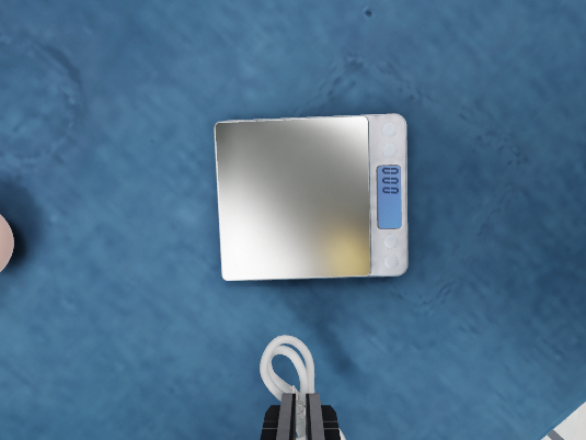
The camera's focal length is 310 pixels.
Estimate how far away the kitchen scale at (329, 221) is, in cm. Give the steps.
Real size: about 12.0 cm
Opposite edges: (218, 201), (407, 194)
Size in pixels = sqrt((407 - 218)^2 + (201 - 194)^2) = 189 px
Depth = focal length * real size / size in pixels = 310 * 12.0 / 189 = 19.7 cm
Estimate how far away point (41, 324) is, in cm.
22.1
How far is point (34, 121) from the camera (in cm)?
21.0
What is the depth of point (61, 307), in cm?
22.0
